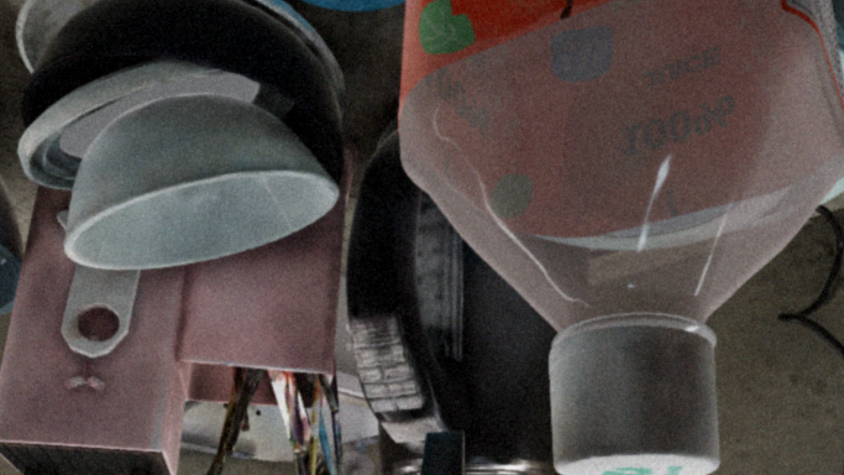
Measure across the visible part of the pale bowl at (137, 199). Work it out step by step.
Real size ≈ 12.2 cm
Opposite edges: (70, 200), (313, 155)
Size in the image = sqrt((313 - 70)^2 + (200 - 155)^2) = 247 px
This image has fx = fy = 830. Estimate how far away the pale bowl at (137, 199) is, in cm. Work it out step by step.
Depth = focal length * real size / size in the image = 830 * 12.2 / 247 = 41.0 cm
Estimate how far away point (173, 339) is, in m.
0.526
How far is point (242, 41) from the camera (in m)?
0.408
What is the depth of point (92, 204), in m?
0.400
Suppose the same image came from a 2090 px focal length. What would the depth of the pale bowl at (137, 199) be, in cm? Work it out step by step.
Depth = focal length * real size / size in the image = 2090 * 12.2 / 247 = 103.2 cm
